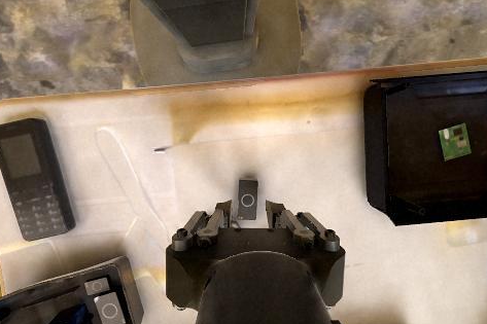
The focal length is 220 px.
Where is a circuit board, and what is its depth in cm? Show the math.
Position in the image: (455, 136)
Edges: (450, 126), (458, 157)
Size in pixels = sqrt((458 - 450)**2 + (157 - 126)**2) = 32 px
Real size ~ 3.4 cm
Distance = focal length * real size / size in pixels = 220 * 3.4 / 32 = 23.4 cm
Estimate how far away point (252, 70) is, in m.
0.711
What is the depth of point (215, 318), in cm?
6.3
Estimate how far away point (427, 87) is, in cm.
23.1
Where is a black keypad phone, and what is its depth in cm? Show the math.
Position in the image: (37, 208)
Edges: (15, 120), (50, 236)
Size in pixels = sqrt((50 - 15)**2 + (236 - 120)**2) = 121 px
Real size ~ 11.9 cm
Distance = focal length * real size / size in pixels = 220 * 11.9 / 121 = 21.6 cm
